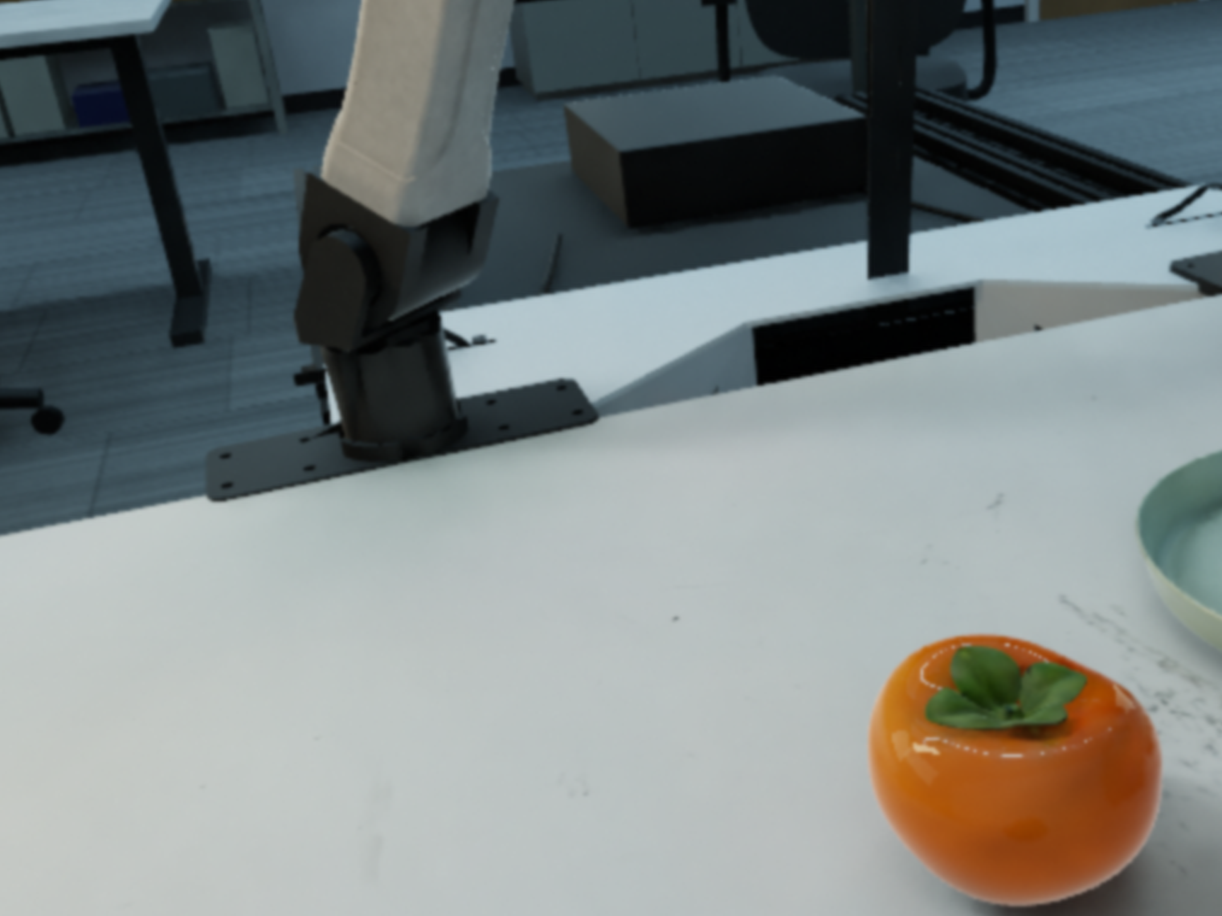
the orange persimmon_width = 8 cm.
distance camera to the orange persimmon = 39 cm.
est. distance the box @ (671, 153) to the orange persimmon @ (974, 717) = 89 cm.
